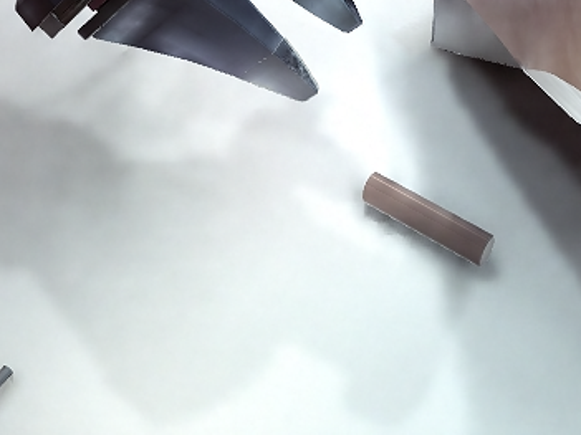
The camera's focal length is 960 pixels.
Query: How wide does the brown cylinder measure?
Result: 1.4 cm
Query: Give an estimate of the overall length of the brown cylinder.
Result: 5.8 cm
